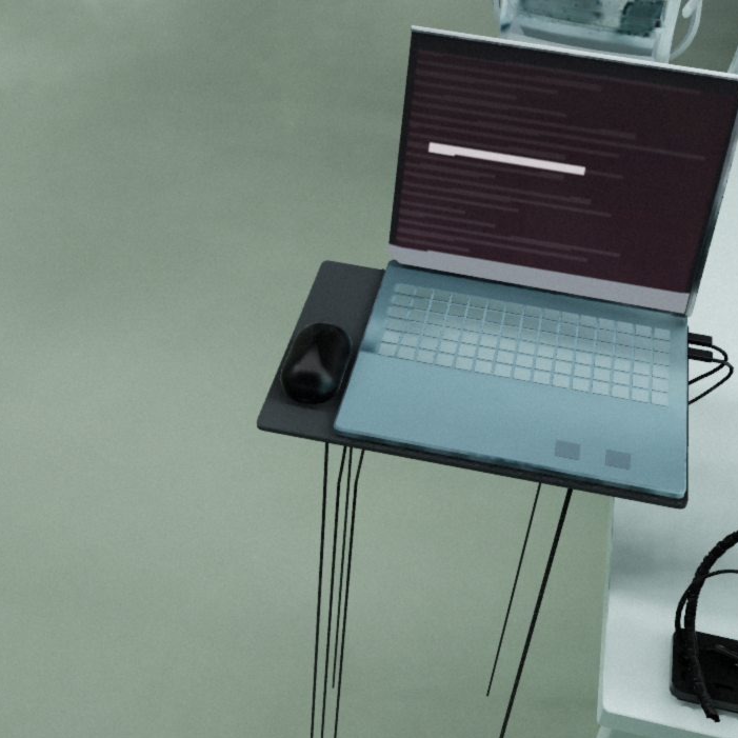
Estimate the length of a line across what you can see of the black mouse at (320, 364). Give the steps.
Real span ≈ 5.4 cm
Opposite edges: (288, 353), (344, 372)
Span in pixels = √((344 - 288)² + (372 - 353)²) = 59 px
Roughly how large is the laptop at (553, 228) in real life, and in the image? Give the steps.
Real span ≈ 39.3 cm
Opposite edges: (509, 467), (586, 51)
Span in pixels = √((586 - 509)² + (467 - 51)²) = 423 px
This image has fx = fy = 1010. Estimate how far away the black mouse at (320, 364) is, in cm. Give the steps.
Depth = focal length × real span / span in pixels = 1010 × 5.4 / 59 = 92.4 cm
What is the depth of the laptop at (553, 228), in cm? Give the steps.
Depth = focal length × real span / span in pixels = 1010 × 39.3 / 423 = 93.8 cm
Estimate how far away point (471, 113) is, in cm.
97.4
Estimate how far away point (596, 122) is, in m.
0.96
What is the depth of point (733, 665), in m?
0.89
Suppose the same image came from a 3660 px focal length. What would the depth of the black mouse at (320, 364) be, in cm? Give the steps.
Depth = focal length × real span / span in pixels = 3660 × 5.4 / 59 = 335.0 cm
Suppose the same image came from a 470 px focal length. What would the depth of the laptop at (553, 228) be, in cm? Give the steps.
Depth = focal length × real span / span in pixels = 470 × 39.3 / 423 = 43.7 cm
